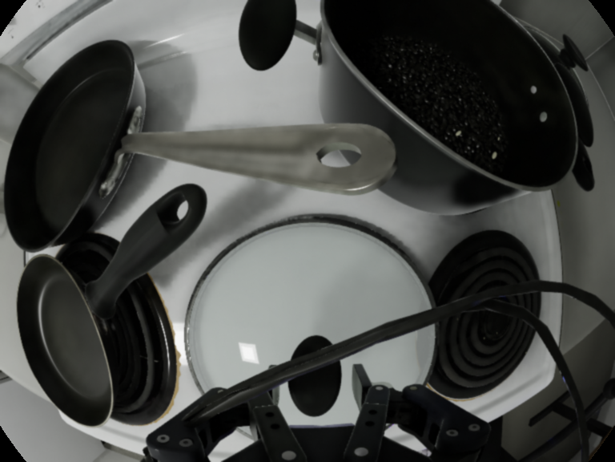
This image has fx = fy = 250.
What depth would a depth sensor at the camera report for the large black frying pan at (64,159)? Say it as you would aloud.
Twenty-one centimetres
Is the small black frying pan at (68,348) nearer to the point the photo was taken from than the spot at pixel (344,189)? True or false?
False
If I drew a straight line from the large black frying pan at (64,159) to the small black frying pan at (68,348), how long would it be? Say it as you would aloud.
Twenty-four centimetres
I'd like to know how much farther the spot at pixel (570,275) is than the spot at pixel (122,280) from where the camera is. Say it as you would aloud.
Seven centimetres
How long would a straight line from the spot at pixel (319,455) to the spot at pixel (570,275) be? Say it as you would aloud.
Thirty-nine centimetres
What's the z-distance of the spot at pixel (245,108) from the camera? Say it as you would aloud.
Twenty-three centimetres
